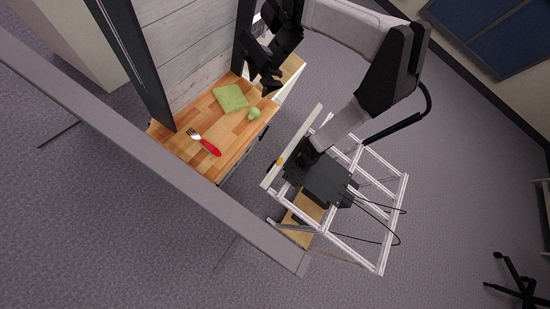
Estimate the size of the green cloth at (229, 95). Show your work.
Physical size ≈ 10.6 cm
Endpoints: (224, 86), (237, 110)
Apparent size = sqrt((237 - 224)^2 + (110 - 86)^2) = 27 px
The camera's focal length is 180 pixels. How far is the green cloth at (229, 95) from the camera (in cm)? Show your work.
Depth = focal length * physical size / apparent size = 180 * 10.6 / 27 = 70.7 cm
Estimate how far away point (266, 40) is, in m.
0.867
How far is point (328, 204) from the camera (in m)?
1.105
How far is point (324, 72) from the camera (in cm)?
179.9
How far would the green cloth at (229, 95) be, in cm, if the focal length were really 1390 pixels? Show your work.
Depth = focal length * physical size / apparent size = 1390 * 10.6 / 27 = 545.7 cm
